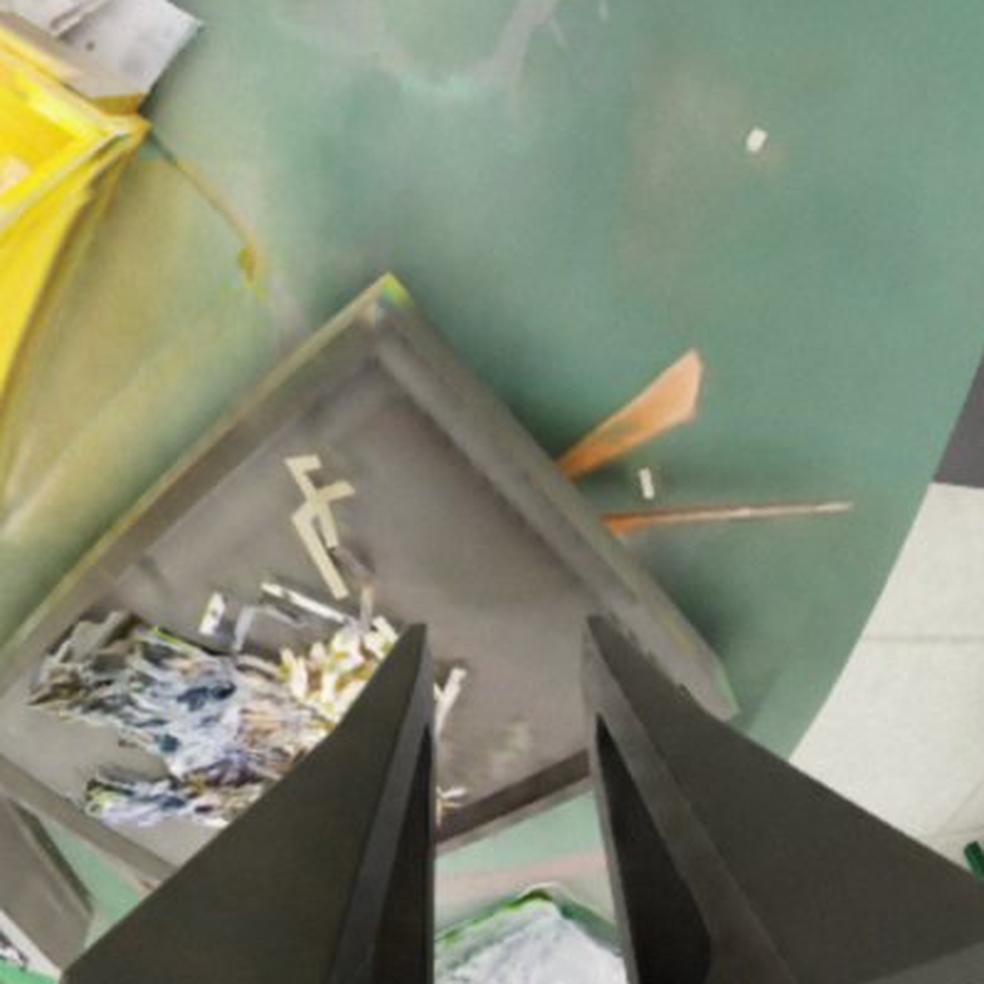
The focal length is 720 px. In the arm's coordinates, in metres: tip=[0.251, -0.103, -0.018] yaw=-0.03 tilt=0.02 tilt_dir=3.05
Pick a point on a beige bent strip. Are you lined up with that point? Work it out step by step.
Beige bent strip: at (304, 467)
Going straight down, the gripper lands at: (498, 488)
Error right in the picture ≈ -0.040 m
Error up in the picture ≈ 0.008 m
Picture right, in the arm's axes = (cos(yaw), sin(yaw)) = (cos(-0.03), sin(-0.03)) = (1.000, -0.030)
Picture up, in the arm's axes = (-sin(yaw), cos(yaw)) = (0.030, 1.000)
Move = error right × picture right + error up × picture up = -0.040 × (1.000, -0.030) + 0.008 × (0.030, 1.000) = (-0.040, 0.009) m
Target = tip + move = (0.251, -0.103) + (-0.040, 0.009) = (0.211, -0.094) m
Length of the move = √((-0.040)² + 0.009²) = 0.041 m
Lined up (within 0.02 m)? 0.041 ≥ 0.02, so no
